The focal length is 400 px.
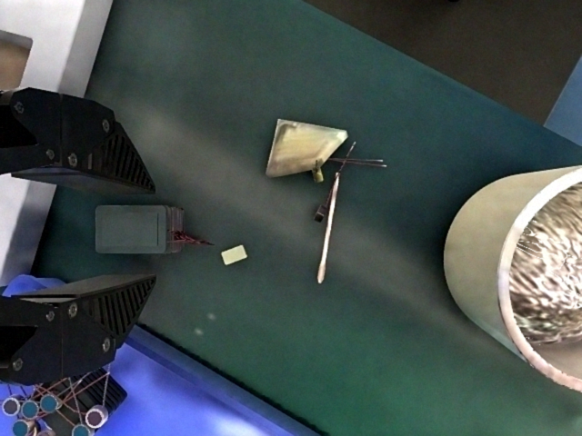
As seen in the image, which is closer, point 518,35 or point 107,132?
point 107,132

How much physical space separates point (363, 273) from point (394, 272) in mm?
17

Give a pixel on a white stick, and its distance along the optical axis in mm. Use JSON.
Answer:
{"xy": [322, 265], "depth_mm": 220}

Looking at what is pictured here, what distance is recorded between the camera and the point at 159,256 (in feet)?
0.748

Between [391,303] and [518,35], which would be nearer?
[391,303]

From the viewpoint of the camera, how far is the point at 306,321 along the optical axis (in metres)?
0.223

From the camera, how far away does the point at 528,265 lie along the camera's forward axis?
0.579 feet

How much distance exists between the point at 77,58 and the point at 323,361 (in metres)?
0.212

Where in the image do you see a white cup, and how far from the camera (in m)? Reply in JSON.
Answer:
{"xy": [482, 230], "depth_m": 0.175}

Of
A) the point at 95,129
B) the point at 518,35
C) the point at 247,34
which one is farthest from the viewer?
the point at 518,35

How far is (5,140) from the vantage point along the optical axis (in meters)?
0.117

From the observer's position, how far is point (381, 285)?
0.727 ft

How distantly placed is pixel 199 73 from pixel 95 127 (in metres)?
0.098

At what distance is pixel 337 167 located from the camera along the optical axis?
0.225 m

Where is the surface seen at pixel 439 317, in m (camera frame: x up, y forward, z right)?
(-0.054, 0.219, 0.081)

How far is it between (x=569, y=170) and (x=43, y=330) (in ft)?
0.627

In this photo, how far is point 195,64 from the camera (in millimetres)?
231

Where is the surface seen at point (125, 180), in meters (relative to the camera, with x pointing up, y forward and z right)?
(0.016, 0.170, -0.070)

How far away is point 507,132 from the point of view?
22.1 cm
